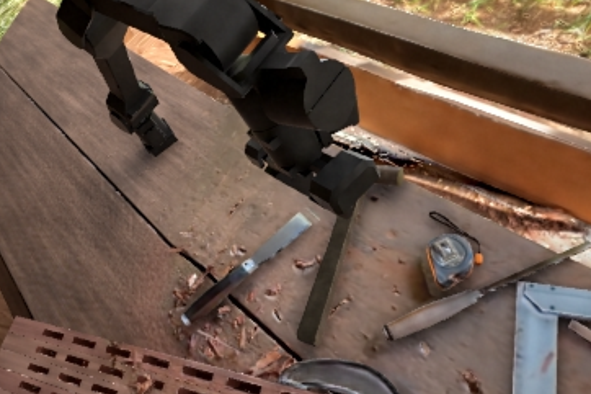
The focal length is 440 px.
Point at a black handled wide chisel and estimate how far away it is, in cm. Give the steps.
Position in the image: (217, 290)
Edges: (183, 321), (305, 218)
Size in the image = √((305 - 183)² + (321 - 218)²) = 160 px
True size ≈ 24.1 cm
Distance = focal length × true size / size in the image = 440 × 24.1 / 160 = 66.3 cm
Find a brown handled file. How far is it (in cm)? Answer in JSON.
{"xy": [431, 317], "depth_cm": 53.2}
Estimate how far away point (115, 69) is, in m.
0.648
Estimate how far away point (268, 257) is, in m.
0.672
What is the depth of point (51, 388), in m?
0.620
